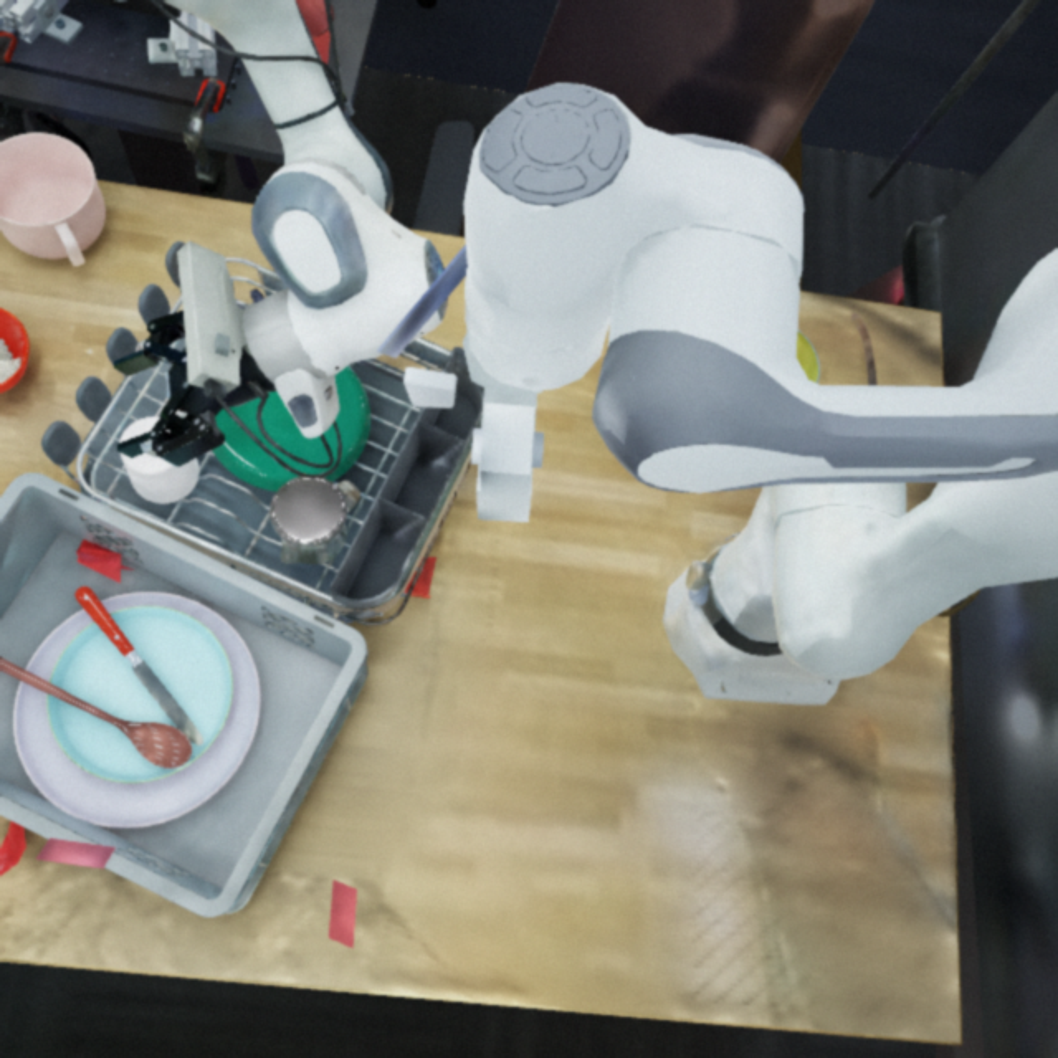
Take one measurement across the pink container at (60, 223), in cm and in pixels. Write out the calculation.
Actual size ≈ 14.3 cm
Edge pixels: (52, 135), (52, 259)
Size in pixels = 259 - 135 = 124 px
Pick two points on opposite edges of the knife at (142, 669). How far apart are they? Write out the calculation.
Actual size ≈ 20.9 cm
Edge pixels: (79, 588), (201, 745)
Size in pixels = sqrt((201 - 79)^2 + (745 - 588)^2) = 199 px
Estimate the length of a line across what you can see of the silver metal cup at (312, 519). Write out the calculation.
Actual size ≈ 7.4 cm
Edge pixels: (271, 519), (345, 519)
Size in pixels = 345 - 271 = 74 px
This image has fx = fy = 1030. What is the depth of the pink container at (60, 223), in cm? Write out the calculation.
Depth = focal length * actual size / size in pixels = 1030 * 14.3 / 124 = 118.8 cm
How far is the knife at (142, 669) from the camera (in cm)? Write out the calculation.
Depth = focal length * actual size / size in pixels = 1030 * 20.9 / 199 = 108.2 cm
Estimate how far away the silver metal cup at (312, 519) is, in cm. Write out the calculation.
Depth = focal length * actual size / size in pixels = 1030 * 7.4 / 74 = 103.0 cm
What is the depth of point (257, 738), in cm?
110.1
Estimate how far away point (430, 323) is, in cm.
89.9
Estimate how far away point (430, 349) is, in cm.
117.0
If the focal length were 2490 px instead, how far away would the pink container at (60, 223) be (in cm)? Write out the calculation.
Depth = focal length * actual size / size in pixels = 2490 * 14.3 / 124 = 287.2 cm
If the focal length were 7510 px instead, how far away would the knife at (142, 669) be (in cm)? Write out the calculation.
Depth = focal length * actual size / size in pixels = 7510 * 20.9 / 199 = 788.7 cm
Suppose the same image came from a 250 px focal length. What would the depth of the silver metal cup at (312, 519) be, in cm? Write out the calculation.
Depth = focal length * actual size / size in pixels = 250 * 7.4 / 74 = 25.0 cm
